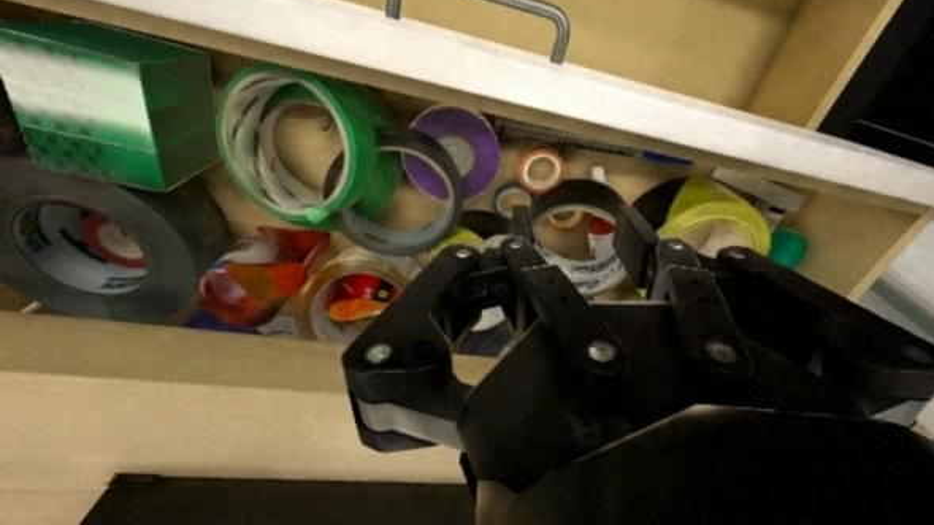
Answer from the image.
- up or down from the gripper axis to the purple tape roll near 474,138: up
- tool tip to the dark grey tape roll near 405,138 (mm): 127
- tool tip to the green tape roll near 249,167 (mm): 208
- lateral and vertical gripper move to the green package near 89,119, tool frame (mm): left by 262, up by 40
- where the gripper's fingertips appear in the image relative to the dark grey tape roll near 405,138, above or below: below
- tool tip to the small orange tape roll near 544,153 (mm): 123
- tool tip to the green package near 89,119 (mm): 270
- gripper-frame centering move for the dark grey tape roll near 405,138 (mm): left by 95, up by 24
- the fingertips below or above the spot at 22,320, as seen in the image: above
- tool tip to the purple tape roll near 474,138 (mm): 123
